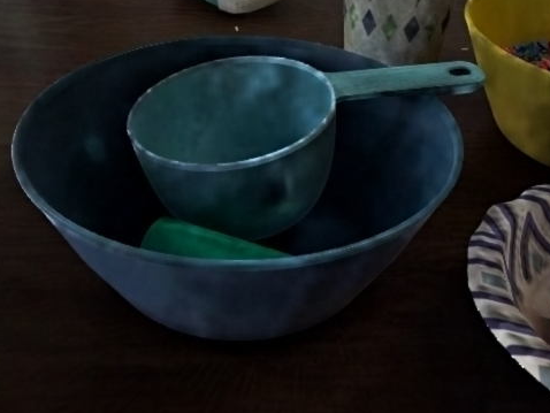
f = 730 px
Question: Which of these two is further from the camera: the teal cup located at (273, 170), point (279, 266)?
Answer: The teal cup located at (273, 170), by depth.

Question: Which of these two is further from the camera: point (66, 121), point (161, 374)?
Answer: Point (66, 121), by depth.

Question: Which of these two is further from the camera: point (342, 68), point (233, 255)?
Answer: Point (342, 68), by depth.

